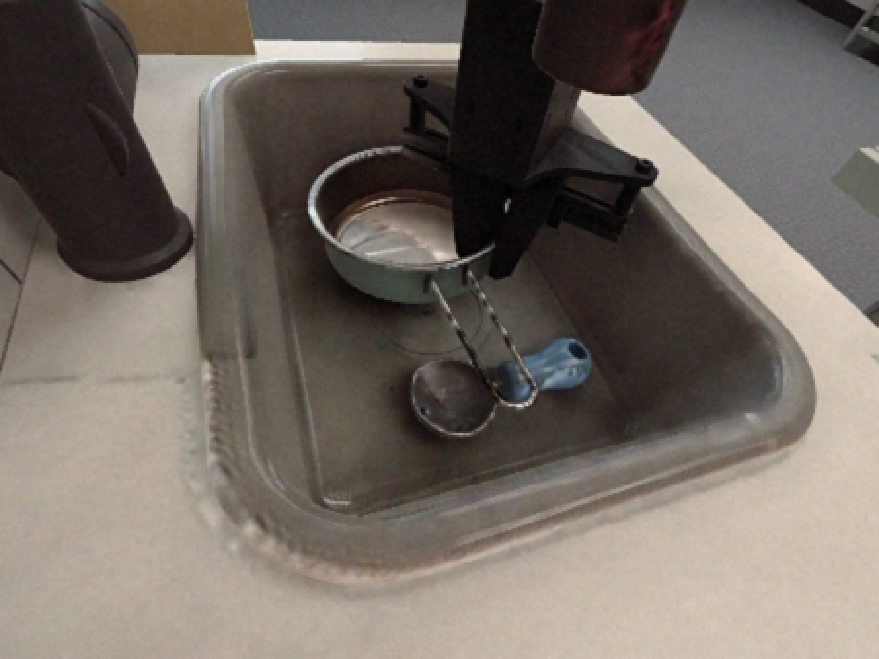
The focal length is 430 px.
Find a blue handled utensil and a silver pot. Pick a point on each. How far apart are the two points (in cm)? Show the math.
Blue handled utensil: at (441, 396), depth ≈ 19.1 cm
Silver pot: at (396, 203), depth ≈ 25.2 cm
Gap in the image plane ≈ 11.4 cm
Depth gap = 25.2 - 19.1 = 6.1 cm
Distance = sqrt(gap in the image plane^2 + depth gap^2) = sqrt(11.4^2 + 6.1^2) = 12.9 cm
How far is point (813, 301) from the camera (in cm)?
16.5
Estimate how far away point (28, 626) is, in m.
0.081
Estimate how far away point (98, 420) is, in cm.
10.4
